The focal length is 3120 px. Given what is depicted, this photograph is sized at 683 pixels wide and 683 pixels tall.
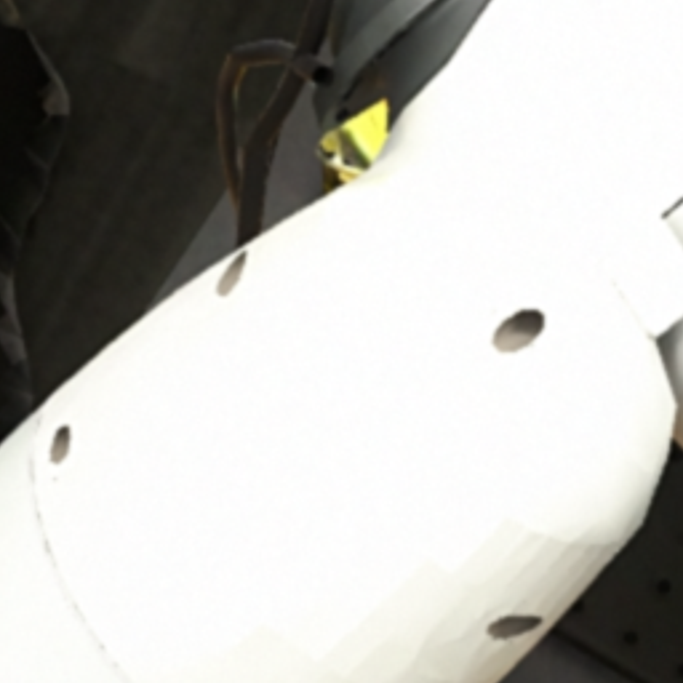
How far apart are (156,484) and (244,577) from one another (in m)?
0.026

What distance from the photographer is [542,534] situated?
61.4 cm

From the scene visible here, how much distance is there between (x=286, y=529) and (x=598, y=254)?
8.6cm

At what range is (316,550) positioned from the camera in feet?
2.011

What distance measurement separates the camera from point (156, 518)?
62.6 centimetres

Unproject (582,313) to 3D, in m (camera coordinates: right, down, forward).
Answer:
(0.048, -0.006, 0.621)

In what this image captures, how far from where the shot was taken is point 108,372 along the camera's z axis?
65.2 cm

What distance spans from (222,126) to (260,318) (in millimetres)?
133

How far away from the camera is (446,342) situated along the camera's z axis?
1.981ft

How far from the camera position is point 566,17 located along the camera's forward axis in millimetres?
646

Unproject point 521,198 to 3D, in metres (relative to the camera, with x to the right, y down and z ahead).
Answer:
(0.037, -0.029, 0.638)

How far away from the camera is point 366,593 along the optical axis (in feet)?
2.021

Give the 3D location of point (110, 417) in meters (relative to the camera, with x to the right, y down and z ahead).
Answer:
(-0.047, 0.016, 0.640)

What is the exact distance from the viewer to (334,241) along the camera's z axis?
62.1 centimetres

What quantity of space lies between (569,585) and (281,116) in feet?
0.412

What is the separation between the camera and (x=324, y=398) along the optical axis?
609 millimetres
